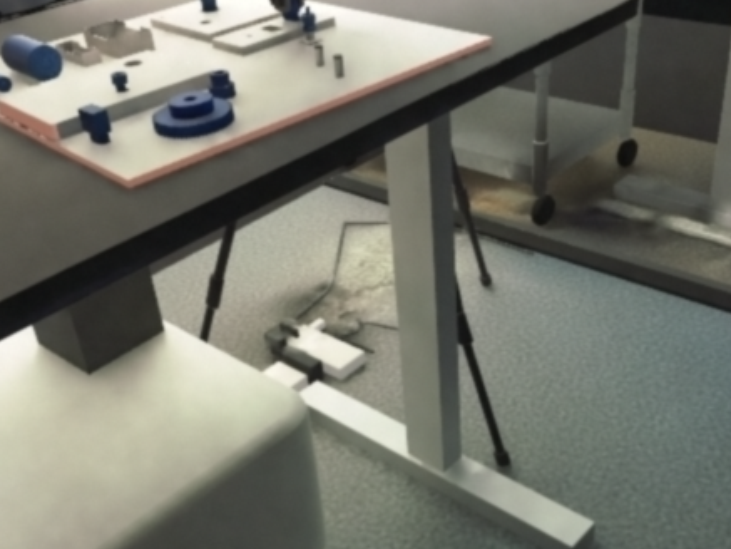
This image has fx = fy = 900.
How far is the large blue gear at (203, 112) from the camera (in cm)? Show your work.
Physical span ≈ 6.1 cm
Opposite edges: (152, 119), (232, 109)
Apparent span = sqrt((232 - 152)^2 + (119 - 109)^2) = 81 px
Depth = focal length * physical span / apparent span = 900 * 6.1 / 81 = 67.8 cm
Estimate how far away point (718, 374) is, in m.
1.747
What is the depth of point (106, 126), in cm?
67.5
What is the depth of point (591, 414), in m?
1.678
